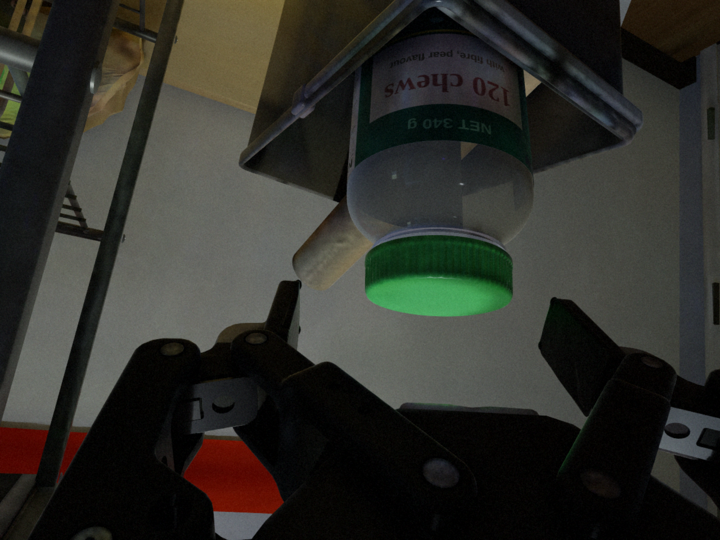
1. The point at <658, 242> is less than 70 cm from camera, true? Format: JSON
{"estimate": false}
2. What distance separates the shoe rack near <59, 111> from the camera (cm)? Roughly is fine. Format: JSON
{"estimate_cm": 13}
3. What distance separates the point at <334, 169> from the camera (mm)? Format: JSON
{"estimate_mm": 384}
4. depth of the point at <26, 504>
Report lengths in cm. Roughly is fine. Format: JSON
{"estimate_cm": 31}
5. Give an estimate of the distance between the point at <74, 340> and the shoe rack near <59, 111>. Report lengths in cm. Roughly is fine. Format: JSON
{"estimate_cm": 29}
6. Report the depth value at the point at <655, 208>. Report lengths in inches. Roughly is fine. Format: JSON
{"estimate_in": 59}
